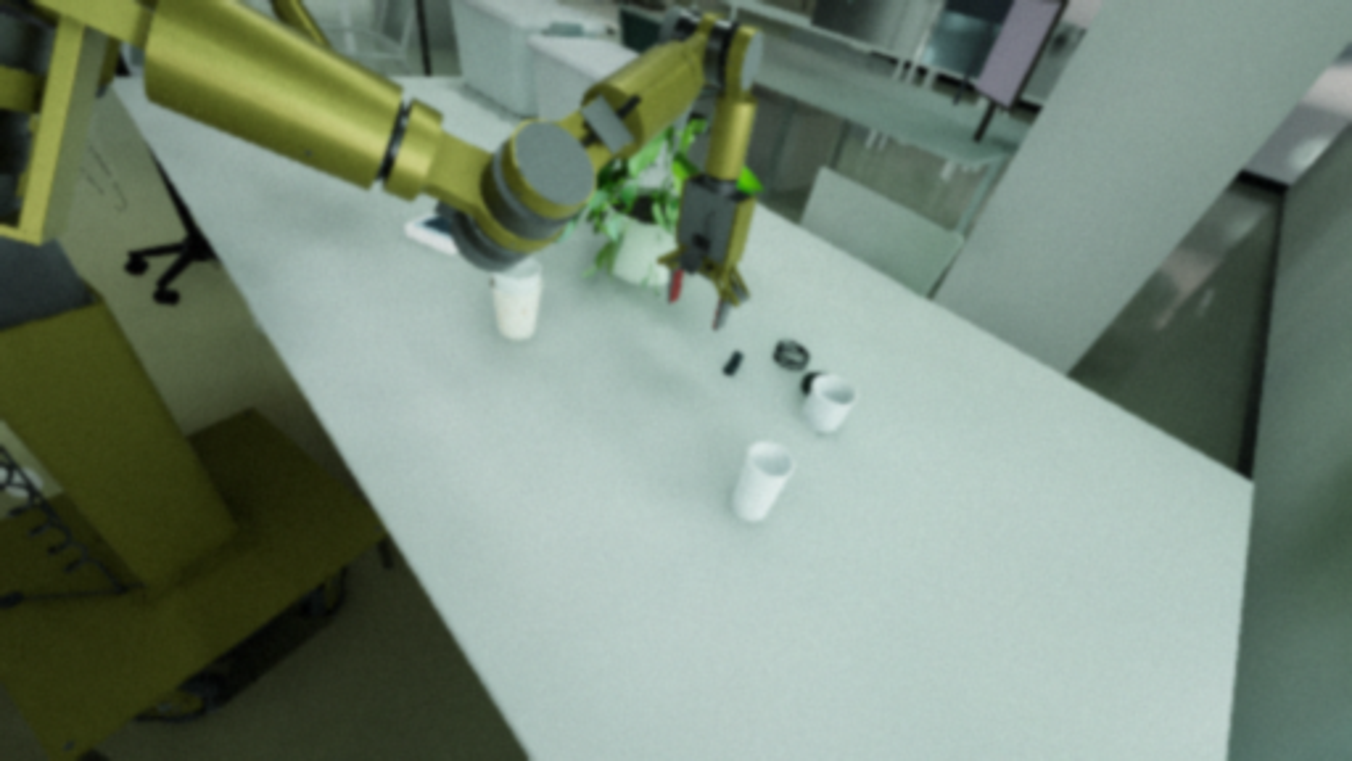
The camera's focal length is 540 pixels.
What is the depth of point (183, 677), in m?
0.833
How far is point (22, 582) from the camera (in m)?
0.889
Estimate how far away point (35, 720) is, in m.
0.764
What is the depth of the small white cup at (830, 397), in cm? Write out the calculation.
True span: about 8.7 cm
Endpoints: (815, 428), (840, 378)
Span in pixels = sqrt((840 - 815)^2 + (428 - 378)^2) = 56 px
Depth = focal length * true span / span in pixels = 540 * 8.7 / 56 = 83.9 cm
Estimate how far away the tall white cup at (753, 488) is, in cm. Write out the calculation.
True span: about 10.1 cm
Endpoints: (738, 515), (778, 445)
Span in pixels = sqrt((778 - 738)^2 + (515 - 445)^2) = 81 px
Depth = focal length * true span / span in pixels = 540 * 10.1 / 81 = 67.3 cm
